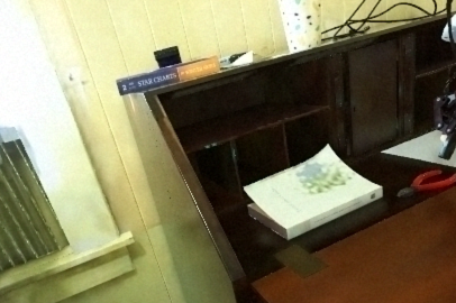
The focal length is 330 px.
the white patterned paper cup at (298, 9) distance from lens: 60.1 centimetres
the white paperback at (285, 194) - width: 20.4 centimetres
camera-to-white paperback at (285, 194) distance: 57.8 centimetres
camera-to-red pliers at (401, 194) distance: 54.6 centimetres
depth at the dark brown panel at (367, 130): 74.7 centimetres
